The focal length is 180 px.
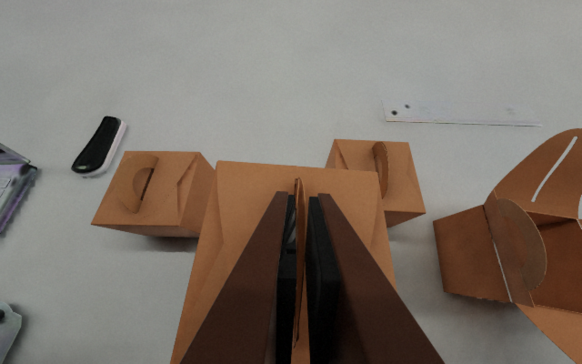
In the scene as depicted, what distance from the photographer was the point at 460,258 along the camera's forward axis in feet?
0.723

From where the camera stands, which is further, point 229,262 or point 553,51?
point 553,51

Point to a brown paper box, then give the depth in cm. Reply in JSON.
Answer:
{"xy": [544, 257], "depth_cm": 11.8}

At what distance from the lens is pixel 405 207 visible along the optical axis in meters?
0.198

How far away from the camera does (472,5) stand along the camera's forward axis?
1.754 ft

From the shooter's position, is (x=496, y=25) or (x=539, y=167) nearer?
(x=539, y=167)

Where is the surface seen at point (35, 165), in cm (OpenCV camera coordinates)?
(-44.8, -2.9, 31.9)

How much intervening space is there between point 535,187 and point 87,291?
54.6 cm

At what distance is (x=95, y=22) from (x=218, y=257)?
0.820 metres

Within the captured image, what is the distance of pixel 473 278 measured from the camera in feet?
0.662

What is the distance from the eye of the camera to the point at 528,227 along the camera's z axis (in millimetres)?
128

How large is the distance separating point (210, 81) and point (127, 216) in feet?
1.098

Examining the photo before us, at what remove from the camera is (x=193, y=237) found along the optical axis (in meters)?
0.265

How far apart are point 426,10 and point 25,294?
1017mm

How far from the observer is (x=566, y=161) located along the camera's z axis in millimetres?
181

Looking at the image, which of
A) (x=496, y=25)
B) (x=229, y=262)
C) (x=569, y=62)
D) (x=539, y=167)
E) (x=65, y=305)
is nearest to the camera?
(x=229, y=262)

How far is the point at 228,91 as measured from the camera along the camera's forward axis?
15.44 inches

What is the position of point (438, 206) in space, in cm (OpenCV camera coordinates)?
(23.1, 3.8, 28.5)
